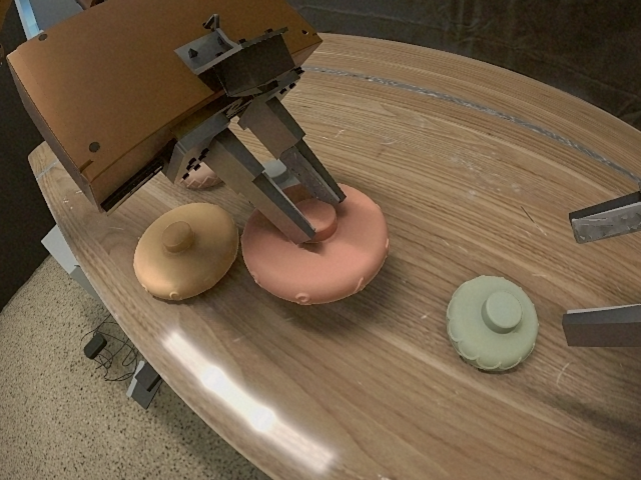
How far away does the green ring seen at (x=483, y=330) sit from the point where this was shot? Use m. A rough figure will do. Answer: approximately 0.16 m
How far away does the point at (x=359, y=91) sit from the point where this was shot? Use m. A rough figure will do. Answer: approximately 0.41 m
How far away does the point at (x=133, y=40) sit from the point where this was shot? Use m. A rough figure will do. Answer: approximately 0.10 m
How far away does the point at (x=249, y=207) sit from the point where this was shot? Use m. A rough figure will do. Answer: approximately 0.27 m
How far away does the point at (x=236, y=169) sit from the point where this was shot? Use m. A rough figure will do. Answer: approximately 0.14 m
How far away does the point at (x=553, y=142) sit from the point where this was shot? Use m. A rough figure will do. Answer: approximately 0.32 m
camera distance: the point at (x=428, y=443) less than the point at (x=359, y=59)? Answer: yes
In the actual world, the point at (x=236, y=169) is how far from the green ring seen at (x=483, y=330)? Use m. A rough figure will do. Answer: approximately 0.16 m
